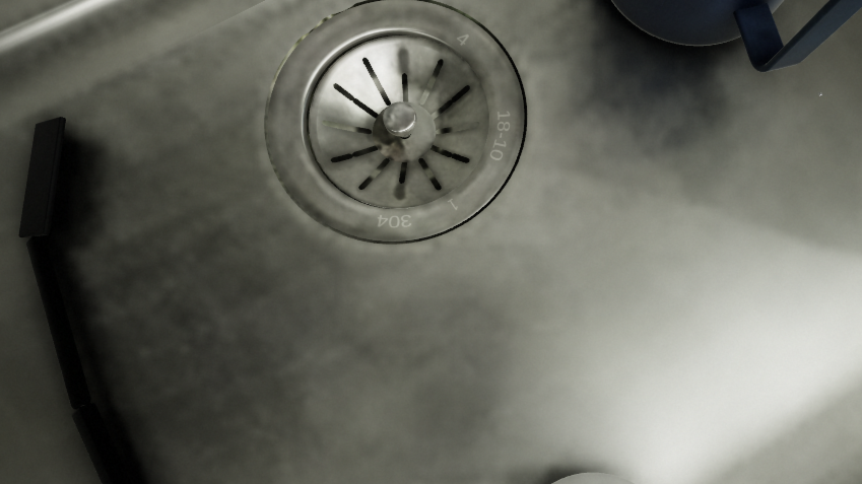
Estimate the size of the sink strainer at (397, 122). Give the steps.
Actual size ≈ 8.2 cm
Edges: (308, 122), (489, 122)
Size in pixels = 489 - 308 = 181 px
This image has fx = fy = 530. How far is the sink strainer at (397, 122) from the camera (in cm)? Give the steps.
Depth = focal length * actual size / size in pixels = 530 * 8.2 / 181 = 24.0 cm
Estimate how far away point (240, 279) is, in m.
0.22
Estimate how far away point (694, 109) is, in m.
0.24
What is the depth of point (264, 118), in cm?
23.6
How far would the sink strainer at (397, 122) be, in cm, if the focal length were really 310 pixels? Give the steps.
Depth = focal length * actual size / size in pixels = 310 * 8.2 / 181 = 14.0 cm
